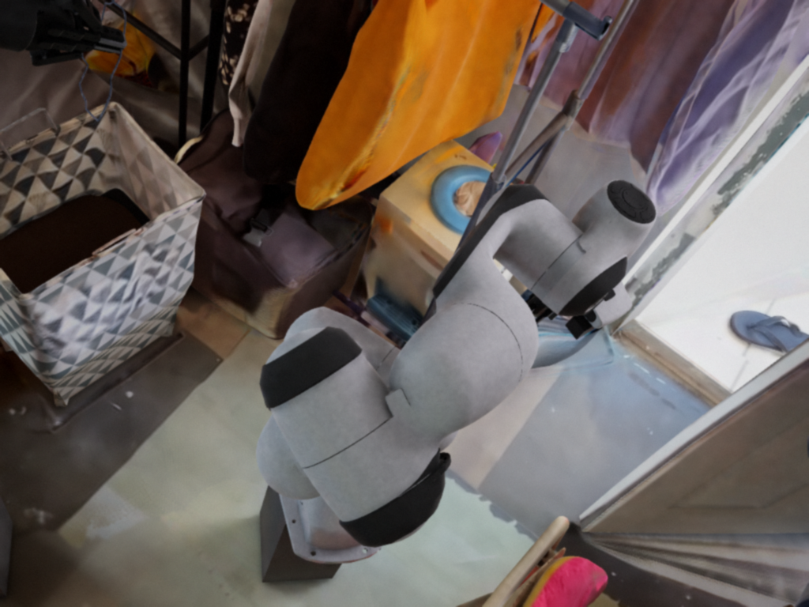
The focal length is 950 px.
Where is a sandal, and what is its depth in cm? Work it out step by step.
Location: (761, 328)
Endpoints: (763, 349), (772, 317)
Size in pixels = sqrt((772 - 763)**2 + (349 - 317)**2) = 33 px
Actual size ~ 8.7 cm
Distance = focal length * actual size / size in pixels = 950 * 8.7 / 33 = 250.5 cm
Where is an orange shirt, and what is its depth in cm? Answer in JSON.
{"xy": [415, 94], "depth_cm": 154.9}
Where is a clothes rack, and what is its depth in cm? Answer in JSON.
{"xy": [506, 176], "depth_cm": 163.0}
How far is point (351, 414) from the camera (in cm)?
85.5
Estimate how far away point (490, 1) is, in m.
1.591
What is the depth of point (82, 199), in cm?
180.8
